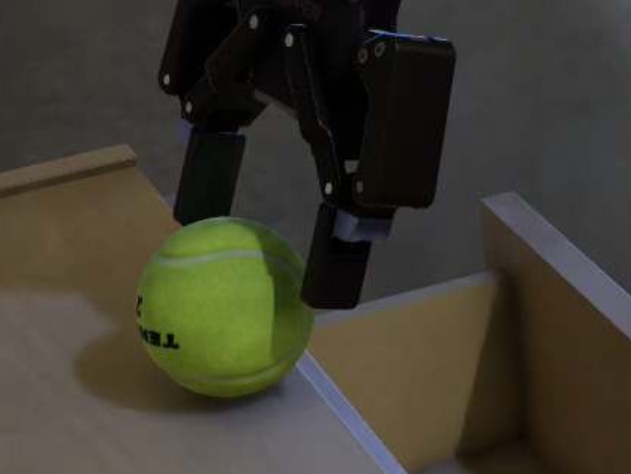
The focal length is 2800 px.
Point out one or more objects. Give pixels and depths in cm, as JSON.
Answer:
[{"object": "yellow green ball", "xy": [242, 290], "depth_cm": 100.9}]

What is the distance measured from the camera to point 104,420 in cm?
104.2

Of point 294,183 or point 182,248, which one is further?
point 294,183

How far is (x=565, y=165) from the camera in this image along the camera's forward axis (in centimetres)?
144.0

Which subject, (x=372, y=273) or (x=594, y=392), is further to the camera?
(x=372, y=273)

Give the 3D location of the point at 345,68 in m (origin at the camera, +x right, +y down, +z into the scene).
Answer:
(0.011, -0.059, 0.982)

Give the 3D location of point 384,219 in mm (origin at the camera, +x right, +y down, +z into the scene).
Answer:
(24, -6, 980)

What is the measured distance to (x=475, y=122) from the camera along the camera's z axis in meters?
1.414

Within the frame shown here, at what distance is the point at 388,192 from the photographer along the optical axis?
96.0cm

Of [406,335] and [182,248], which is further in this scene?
[406,335]

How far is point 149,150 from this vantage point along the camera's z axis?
1364mm

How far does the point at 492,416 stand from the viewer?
1.339m

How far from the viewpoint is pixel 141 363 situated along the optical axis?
1.080 metres

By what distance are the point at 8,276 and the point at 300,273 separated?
0.181 metres

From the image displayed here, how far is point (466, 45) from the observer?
1.396m

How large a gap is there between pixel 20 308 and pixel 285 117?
11.09 inches

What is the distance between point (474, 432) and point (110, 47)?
0.253 m

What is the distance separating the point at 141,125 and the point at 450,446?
21.5 cm
